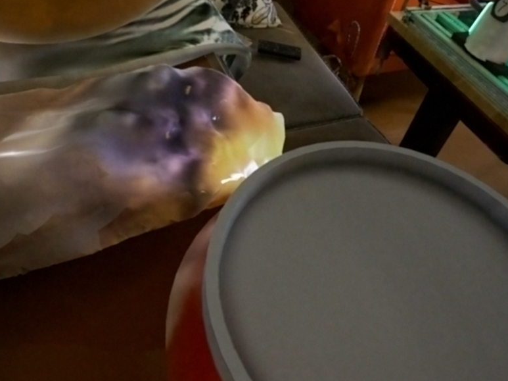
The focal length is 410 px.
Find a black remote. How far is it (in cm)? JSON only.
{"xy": [292, 50], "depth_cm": 148.4}
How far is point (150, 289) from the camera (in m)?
0.183
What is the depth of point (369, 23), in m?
1.563
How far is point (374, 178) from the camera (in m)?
0.077
